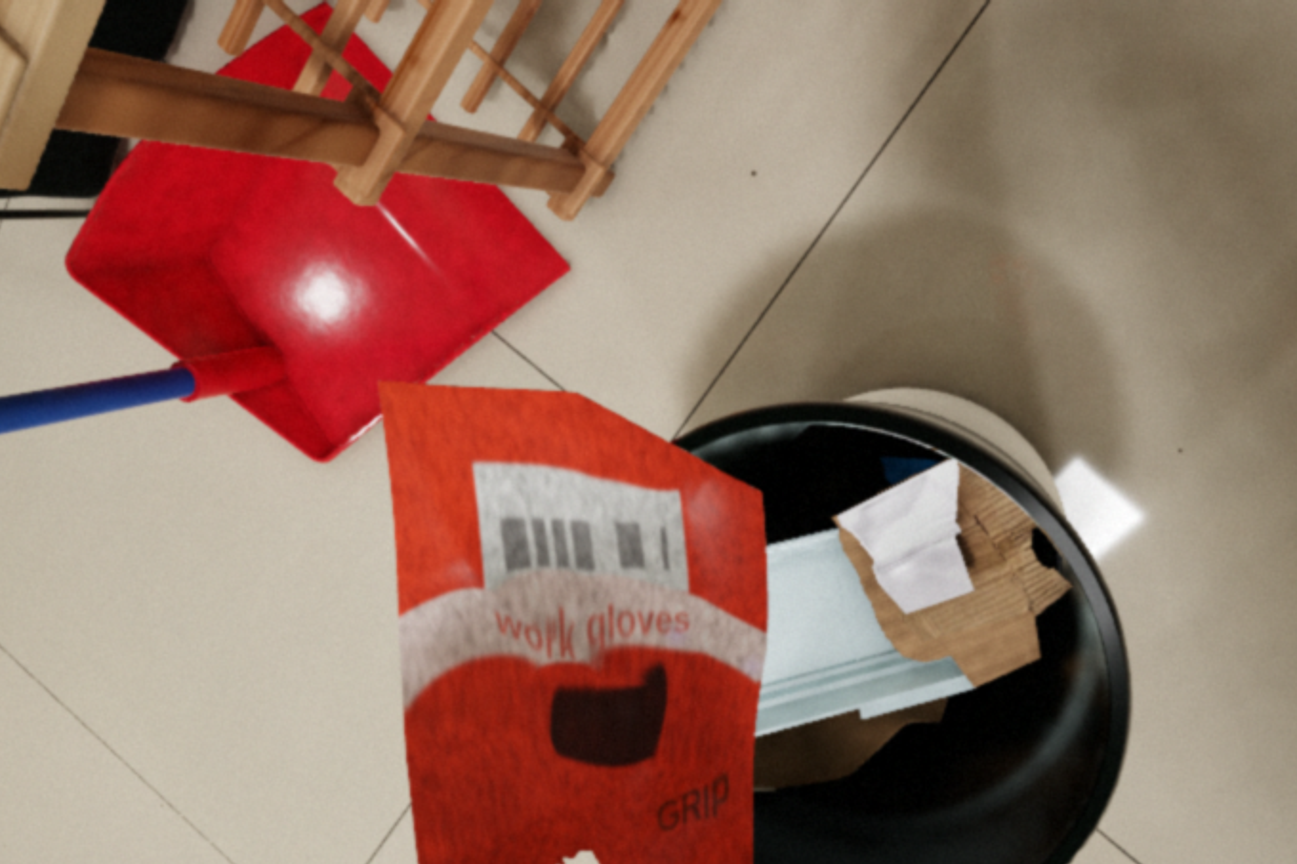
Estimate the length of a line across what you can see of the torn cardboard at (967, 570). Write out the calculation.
Real span ≈ 9.8 cm
Opposite edges: (875, 617), (1031, 538)
Span in pixels = √((1031 − 875)² + (617 − 538)²) = 175 px
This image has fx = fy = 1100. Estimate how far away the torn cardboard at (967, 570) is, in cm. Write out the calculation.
Distance from the camera = focal length × real span / span in pixels = 1100 × 9.8 / 175 = 61.6 cm
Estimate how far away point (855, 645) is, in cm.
67.0
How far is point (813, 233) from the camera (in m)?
0.73
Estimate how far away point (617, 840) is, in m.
0.16
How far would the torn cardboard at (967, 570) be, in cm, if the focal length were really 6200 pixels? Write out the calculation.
Distance from the camera = focal length × real span / span in pixels = 6200 × 9.8 / 175 = 347.2 cm
